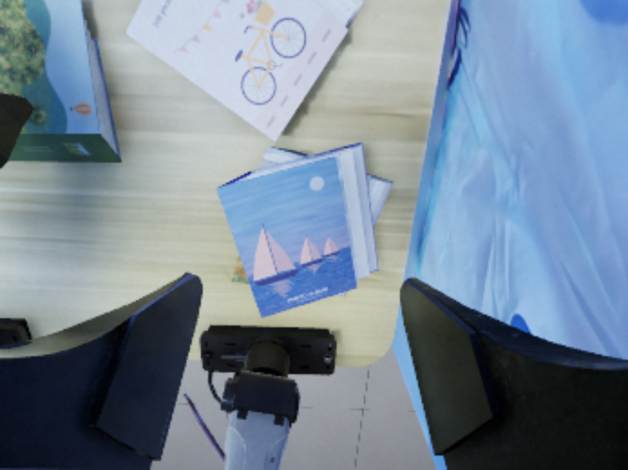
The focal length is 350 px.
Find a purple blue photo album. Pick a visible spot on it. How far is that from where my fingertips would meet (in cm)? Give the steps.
Where the fingertips would meet: at (299, 274), depth: about 14.4 cm
Purple blue photo album: at (306, 210), depth: about 39.0 cm
Ahead = object depth - fingertip depth = 39.0 - 14.4 = 24.6 cm
Right of the fingertips: about 0.9 cm
Down from the fingertips: about -5.4 cm
Straight-line distance = sqrt(ahead^2 + right^2 + down^2) = sqrt(24.6^2 + 0.9^2 + (-5.4)^2) = 25.2 cm
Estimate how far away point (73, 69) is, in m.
0.36
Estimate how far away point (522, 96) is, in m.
0.26
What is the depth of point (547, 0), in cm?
22.7
